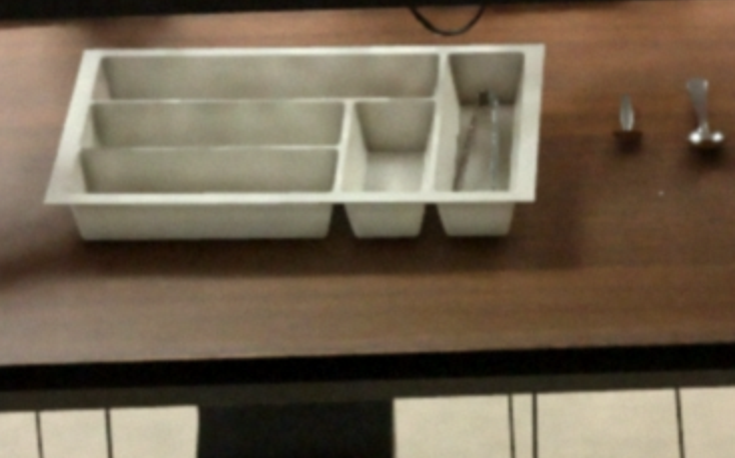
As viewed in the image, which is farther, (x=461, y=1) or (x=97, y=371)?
(x=97, y=371)

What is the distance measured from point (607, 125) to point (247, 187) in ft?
1.18

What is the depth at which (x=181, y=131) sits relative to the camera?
179.04 inches

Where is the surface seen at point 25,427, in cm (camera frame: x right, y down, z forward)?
(-39.3, 22.8, 565.3)

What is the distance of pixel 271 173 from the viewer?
4450 millimetres

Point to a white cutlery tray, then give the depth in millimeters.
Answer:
(225, 111), 4540 millimeters

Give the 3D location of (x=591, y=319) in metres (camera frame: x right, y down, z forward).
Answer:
(0.193, 0.077, 4.227)

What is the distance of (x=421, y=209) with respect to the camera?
14.310 ft

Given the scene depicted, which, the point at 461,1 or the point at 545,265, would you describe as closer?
the point at 461,1

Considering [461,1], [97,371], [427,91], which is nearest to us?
[461,1]

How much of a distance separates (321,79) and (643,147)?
31.9 centimetres

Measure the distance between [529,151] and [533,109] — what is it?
0.09 meters

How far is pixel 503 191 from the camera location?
445.6 centimetres

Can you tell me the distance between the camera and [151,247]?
438.6 centimetres

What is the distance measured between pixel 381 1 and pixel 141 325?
1.494ft

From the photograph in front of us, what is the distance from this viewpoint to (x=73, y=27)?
4831mm

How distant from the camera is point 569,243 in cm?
436.1

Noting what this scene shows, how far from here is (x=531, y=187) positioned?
171.32 inches
